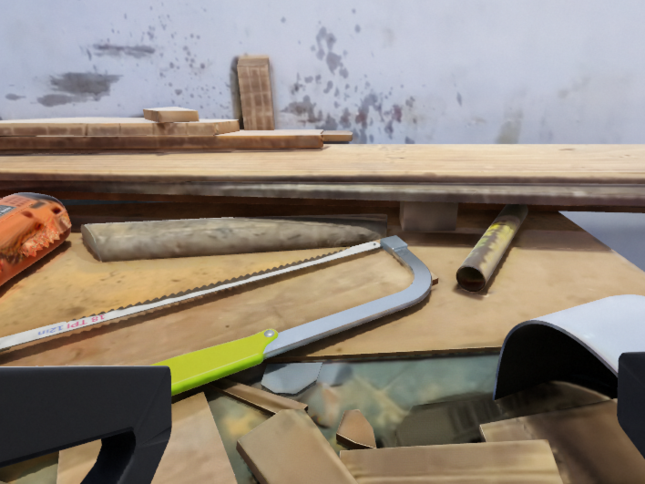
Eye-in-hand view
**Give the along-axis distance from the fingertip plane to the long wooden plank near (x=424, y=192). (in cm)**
33.4

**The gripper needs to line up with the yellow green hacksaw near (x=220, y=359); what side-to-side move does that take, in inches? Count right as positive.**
-3.4

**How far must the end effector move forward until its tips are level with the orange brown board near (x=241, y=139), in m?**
0.404

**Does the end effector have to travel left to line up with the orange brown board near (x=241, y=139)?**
yes

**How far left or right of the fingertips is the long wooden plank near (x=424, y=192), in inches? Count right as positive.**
3.0

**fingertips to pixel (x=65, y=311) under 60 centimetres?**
yes

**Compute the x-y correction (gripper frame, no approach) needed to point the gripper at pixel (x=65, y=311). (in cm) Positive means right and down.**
(-23.7, 4.9)

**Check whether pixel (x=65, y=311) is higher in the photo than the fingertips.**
yes

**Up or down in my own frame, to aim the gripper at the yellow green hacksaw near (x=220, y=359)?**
down

